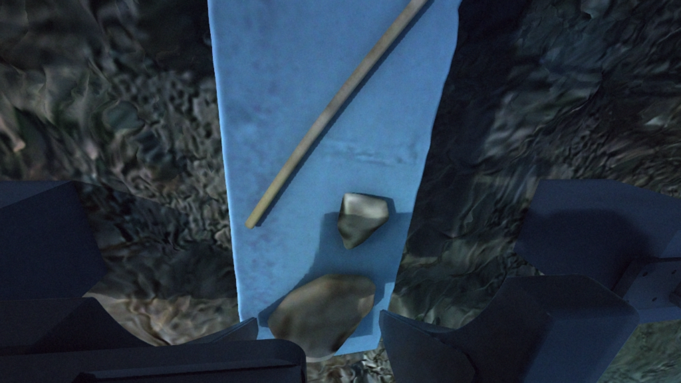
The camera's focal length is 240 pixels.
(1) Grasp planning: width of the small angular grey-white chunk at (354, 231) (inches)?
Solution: I'd say 0.9 in.
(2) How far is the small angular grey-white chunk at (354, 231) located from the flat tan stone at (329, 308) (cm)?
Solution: About 5.0 cm, straight-line.
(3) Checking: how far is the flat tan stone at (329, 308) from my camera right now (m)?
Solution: I'd estimate 0.138 m.
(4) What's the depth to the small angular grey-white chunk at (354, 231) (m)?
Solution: That's 0.124 m.
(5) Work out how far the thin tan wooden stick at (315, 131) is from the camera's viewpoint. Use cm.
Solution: It's about 10.3 cm away.
